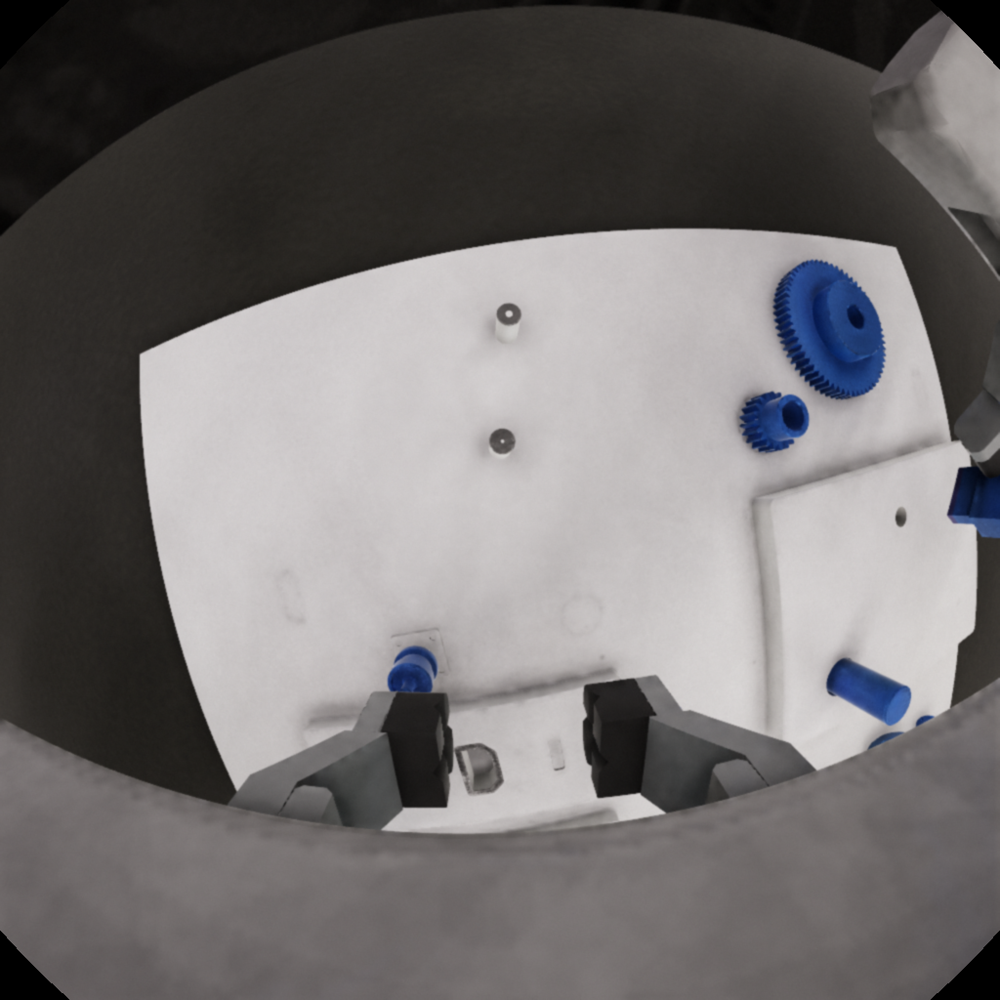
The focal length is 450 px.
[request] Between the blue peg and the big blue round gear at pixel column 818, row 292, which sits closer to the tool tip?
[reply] The blue peg
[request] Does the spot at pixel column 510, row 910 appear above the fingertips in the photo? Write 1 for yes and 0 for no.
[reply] 0
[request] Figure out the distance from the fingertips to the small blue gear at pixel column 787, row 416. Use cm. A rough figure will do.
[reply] 14 cm
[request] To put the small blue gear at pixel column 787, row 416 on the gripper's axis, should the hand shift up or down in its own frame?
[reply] Up
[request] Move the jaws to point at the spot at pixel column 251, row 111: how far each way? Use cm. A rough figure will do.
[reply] Left by 14 cm, up by 24 cm
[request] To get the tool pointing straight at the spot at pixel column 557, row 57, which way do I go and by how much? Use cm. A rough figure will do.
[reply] Right by 3 cm, up by 27 cm
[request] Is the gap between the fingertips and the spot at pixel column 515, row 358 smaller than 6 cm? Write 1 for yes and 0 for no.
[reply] 0
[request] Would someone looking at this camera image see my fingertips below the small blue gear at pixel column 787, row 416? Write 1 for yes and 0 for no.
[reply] 1
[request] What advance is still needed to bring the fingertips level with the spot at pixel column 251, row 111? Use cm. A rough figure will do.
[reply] 9 cm
